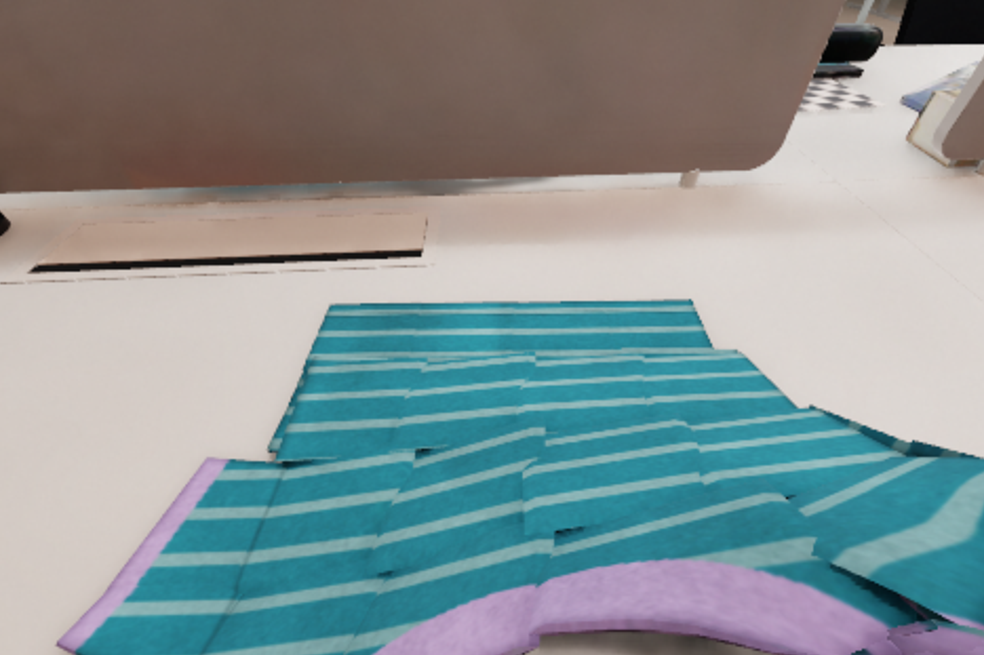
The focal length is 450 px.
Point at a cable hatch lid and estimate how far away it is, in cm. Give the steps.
Location: (228, 236)
Endpoints: (59, 245), (425, 230)
Span in the image = √((425 - 59)² + (245 - 230)²) = 366 px
True span ≈ 37.2 cm
Distance = focal length · true span / span in the image = 450 · 37.2 / 366 = 45.7 cm
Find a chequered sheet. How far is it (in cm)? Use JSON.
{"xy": [833, 93], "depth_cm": 80.1}
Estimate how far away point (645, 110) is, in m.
0.479
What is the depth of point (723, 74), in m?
0.458
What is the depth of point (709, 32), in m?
0.429
